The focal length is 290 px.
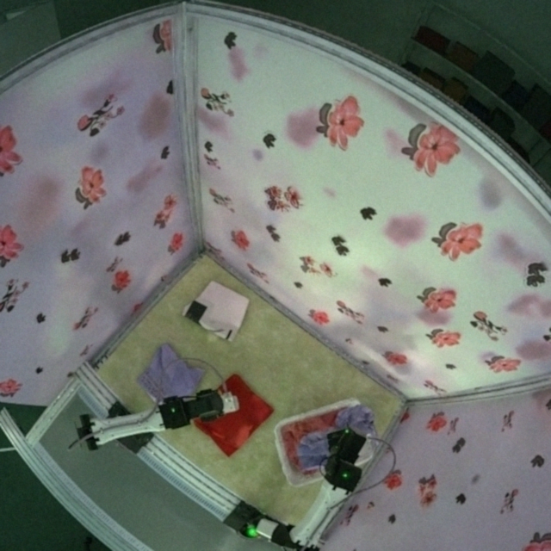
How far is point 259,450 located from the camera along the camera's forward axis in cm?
94.1

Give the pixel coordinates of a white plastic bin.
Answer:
(351, 402)

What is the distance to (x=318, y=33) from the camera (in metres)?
0.33

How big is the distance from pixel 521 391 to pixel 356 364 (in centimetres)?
69.4

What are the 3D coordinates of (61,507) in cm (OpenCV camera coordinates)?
(-149.5, 162.1, 111.2)

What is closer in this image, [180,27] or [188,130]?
[180,27]

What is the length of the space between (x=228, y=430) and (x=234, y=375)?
0.703 ft

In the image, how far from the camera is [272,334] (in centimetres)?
114.6

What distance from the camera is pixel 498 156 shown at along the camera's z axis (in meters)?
0.29

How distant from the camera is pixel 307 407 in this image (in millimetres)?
1041

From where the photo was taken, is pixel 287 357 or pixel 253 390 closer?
pixel 253 390

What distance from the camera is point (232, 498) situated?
84.3 cm

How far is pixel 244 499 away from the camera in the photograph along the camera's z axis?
33.32 inches

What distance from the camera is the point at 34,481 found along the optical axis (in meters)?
1.13

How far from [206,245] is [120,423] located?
2.871 feet

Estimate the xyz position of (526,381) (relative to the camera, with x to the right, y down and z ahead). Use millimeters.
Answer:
(708, 300, 547)

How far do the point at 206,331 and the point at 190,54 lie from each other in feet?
3.12

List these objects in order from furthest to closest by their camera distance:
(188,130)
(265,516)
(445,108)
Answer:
(265,516) → (188,130) → (445,108)
